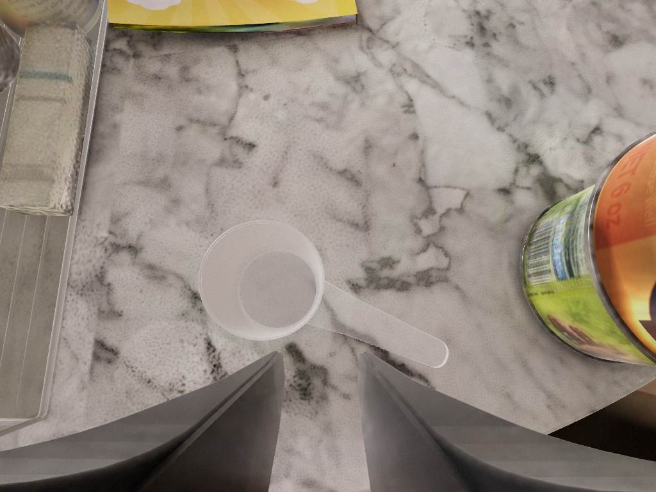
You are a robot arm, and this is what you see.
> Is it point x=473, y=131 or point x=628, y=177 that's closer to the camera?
Point x=628, y=177.
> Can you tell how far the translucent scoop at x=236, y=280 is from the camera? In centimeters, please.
18.7 centimetres.
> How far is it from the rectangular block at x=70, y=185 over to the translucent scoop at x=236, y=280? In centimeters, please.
9.5 centimetres.
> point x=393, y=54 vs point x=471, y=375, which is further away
Point x=393, y=54.
